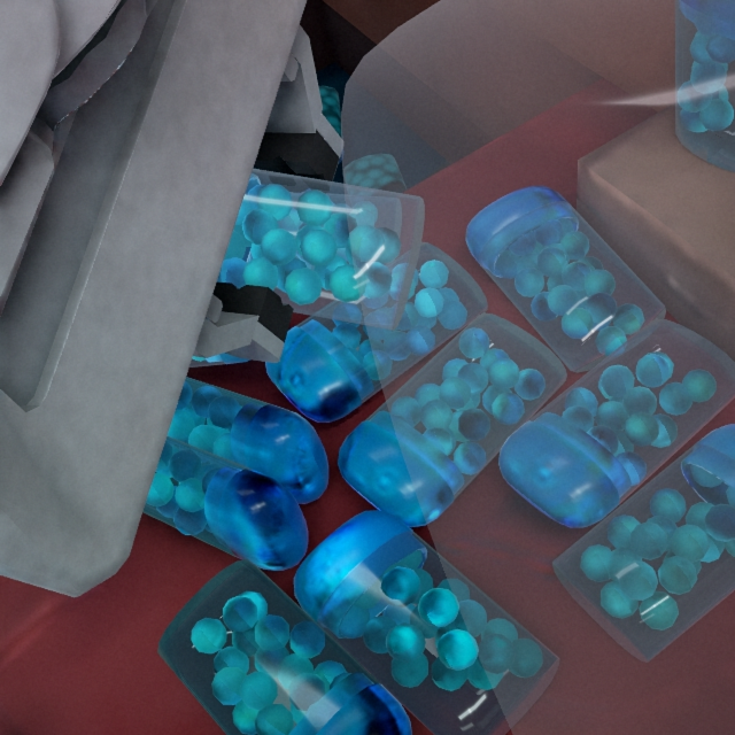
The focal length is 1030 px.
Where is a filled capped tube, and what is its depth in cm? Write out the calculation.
Pixel: (227, 659)
Edge pixels: (212, 718), (309, 615)
Apparent size = sqrt((309 - 212)^2 + (718 - 615)^2) = 141 px
Physical size ≈ 3.6 cm
Distance = focal length * physical size / apparent size = 1030 * 3.6 / 141 = 26.3 cm
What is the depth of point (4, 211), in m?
0.156
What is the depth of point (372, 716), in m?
0.250
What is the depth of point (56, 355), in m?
0.185
